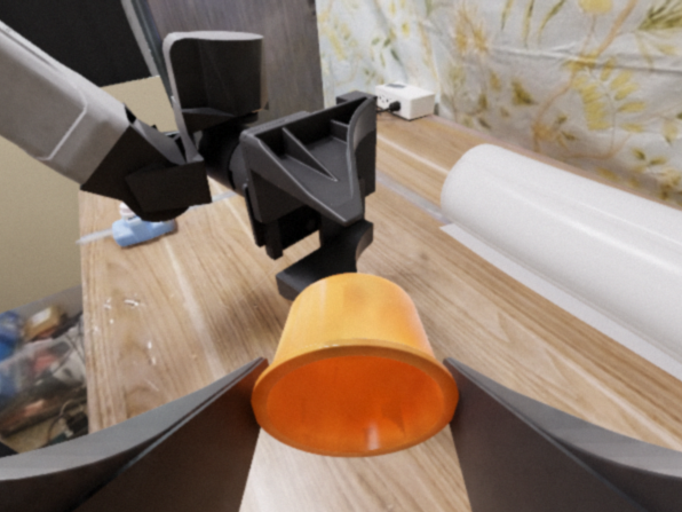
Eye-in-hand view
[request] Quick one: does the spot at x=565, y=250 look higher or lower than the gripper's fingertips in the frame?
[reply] Higher.
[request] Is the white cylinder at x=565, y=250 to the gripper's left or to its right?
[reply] Right.
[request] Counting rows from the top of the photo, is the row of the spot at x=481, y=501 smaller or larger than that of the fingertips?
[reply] Larger.
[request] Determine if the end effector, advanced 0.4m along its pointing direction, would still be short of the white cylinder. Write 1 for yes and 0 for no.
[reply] 0
